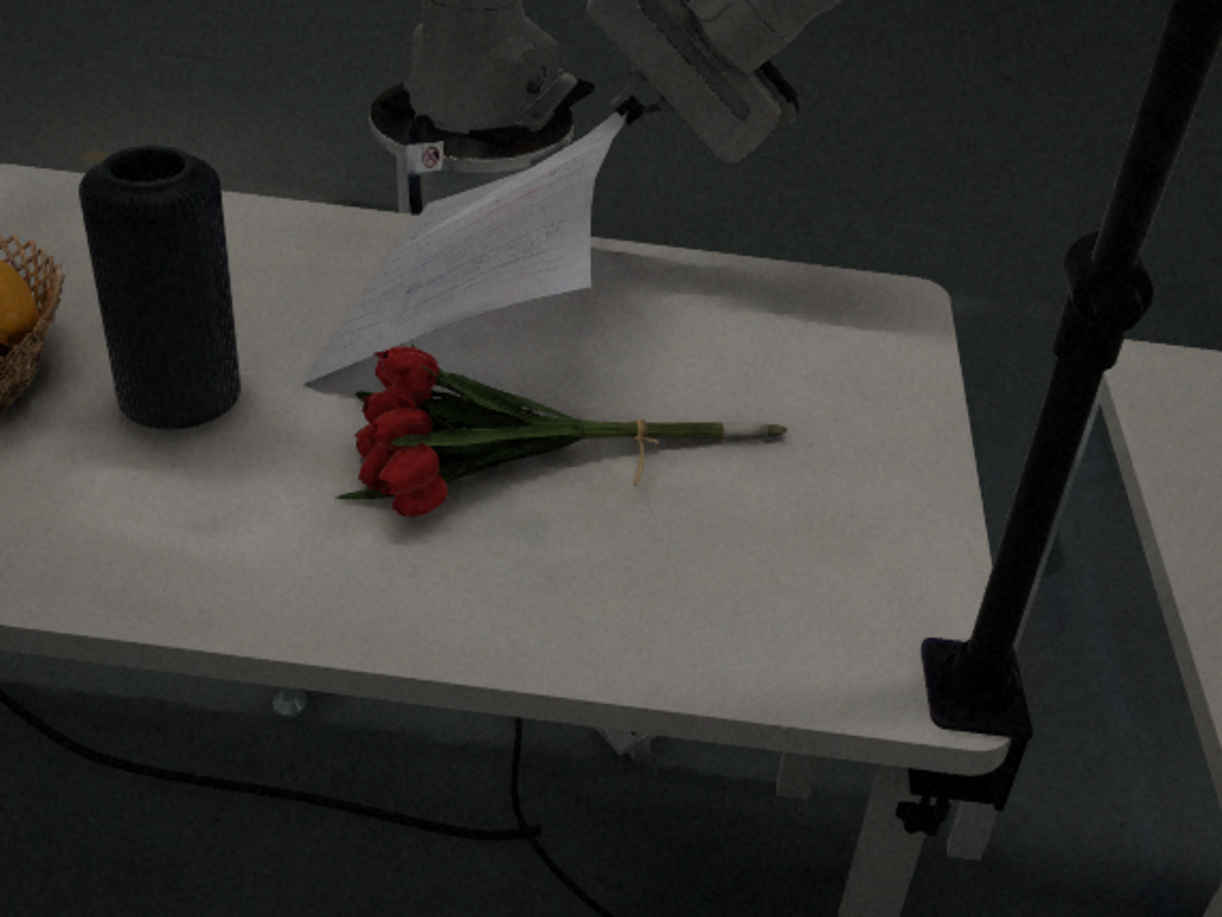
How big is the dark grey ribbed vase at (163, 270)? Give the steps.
Real span ≈ 21.7 cm
Opposite edges: (141, 145), (192, 426)
Span in the image = √((192 − 141)² + (426 − 145)²) = 286 px
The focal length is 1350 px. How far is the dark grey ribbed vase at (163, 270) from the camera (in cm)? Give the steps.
Distance from the camera = focal length × real span ÷ span in the image = 1350 × 21.7 ÷ 286 = 102.4 cm
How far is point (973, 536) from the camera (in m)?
1.044
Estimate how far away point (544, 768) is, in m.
1.738
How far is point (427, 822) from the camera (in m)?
1.642
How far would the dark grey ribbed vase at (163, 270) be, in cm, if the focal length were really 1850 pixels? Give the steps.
Distance from the camera = focal length × real span ÷ span in the image = 1850 × 21.7 ÷ 286 = 140.4 cm
